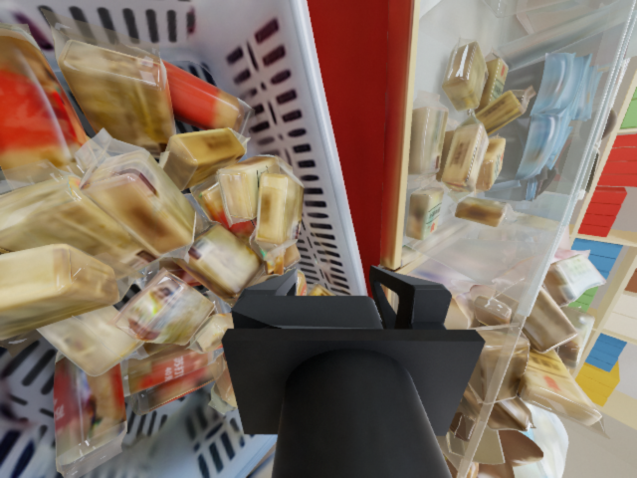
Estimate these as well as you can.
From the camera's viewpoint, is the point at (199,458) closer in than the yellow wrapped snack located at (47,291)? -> no
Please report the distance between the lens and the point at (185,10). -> ~162 millimeters
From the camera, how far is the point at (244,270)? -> ~215 millimeters
